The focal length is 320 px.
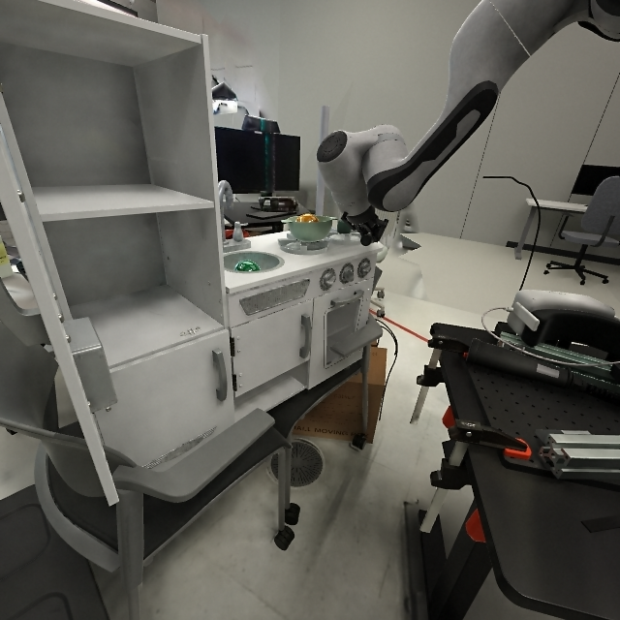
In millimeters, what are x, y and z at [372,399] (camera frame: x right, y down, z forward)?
(252, 362, 1312)

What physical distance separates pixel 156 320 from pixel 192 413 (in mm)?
205

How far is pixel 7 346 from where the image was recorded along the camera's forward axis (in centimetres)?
66.2

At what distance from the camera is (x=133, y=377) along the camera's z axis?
55.1cm

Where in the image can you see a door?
(279,348)

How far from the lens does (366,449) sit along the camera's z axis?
4.550ft

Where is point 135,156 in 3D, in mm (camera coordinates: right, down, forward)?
(-370, -325, 688)

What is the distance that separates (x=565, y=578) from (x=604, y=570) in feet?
0.166

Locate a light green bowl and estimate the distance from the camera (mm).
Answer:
(311, 228), 813 mm

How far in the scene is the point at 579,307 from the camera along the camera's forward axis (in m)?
0.666

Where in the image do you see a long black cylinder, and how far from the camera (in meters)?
(515, 361), 0.603 meters

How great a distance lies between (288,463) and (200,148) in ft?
2.843

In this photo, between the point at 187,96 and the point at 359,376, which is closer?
the point at 187,96

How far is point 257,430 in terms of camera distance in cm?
60.9

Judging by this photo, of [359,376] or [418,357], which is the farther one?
[418,357]

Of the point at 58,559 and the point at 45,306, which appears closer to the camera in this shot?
the point at 45,306

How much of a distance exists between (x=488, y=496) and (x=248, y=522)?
3.067ft

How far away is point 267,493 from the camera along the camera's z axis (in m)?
1.182

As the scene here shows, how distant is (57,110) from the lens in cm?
58.1

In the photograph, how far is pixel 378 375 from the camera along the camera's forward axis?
129.1 centimetres
